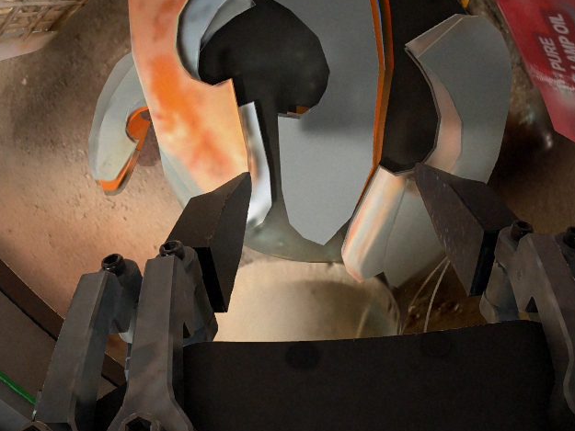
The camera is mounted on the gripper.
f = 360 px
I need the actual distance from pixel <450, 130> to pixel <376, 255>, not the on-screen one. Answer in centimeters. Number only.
8.4

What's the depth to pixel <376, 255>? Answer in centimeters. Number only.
21.0

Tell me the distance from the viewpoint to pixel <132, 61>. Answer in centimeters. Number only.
31.5

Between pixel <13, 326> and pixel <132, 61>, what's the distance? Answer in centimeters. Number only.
45.2

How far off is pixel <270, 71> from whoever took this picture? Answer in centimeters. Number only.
17.2

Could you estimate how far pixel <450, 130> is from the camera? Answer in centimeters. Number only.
17.0

